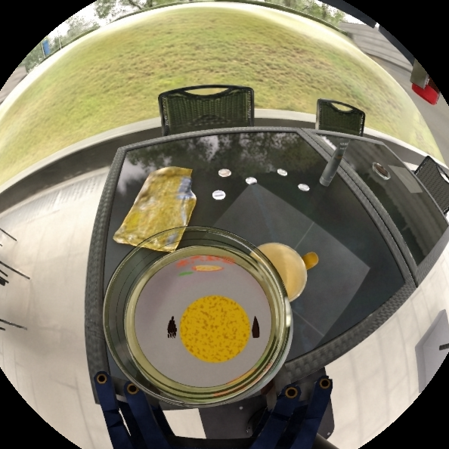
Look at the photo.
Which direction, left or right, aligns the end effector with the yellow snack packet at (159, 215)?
left

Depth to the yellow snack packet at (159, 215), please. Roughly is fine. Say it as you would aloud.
thirty-eight centimetres

